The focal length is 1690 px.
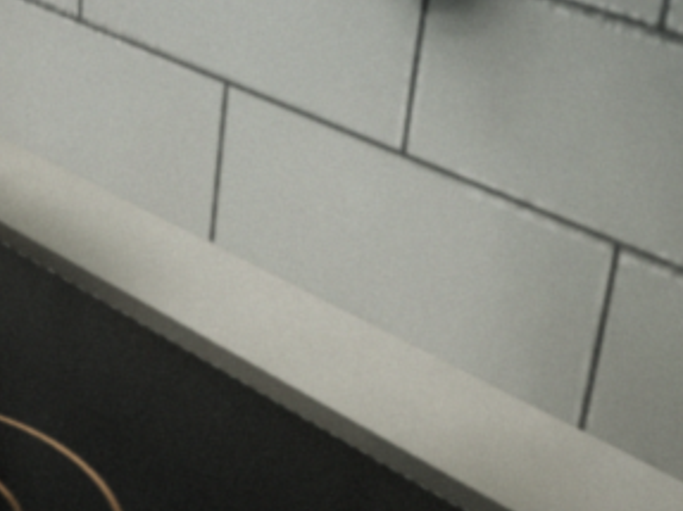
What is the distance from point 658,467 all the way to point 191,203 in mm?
122

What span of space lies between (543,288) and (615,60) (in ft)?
0.146

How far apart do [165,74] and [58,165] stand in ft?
0.157

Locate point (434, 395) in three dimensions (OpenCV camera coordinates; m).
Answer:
(0.017, 0.026, 0.312)

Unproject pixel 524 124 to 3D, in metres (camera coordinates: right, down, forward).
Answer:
(0.032, -0.023, 0.300)

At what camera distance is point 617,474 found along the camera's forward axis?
29.3 cm

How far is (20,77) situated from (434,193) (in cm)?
12.9

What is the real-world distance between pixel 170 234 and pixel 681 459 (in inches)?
5.03

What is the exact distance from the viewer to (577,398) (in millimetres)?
305

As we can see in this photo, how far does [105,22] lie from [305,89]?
0.206 ft

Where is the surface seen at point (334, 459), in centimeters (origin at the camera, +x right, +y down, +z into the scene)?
(-0.1, 3.4, 27.9)

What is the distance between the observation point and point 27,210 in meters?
0.371

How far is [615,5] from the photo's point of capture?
0.282 m

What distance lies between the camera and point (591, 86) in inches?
11.35

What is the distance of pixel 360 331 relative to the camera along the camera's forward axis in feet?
1.093

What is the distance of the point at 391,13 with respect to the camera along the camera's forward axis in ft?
1.036

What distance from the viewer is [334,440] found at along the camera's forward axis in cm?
28.5

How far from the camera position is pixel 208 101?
356mm
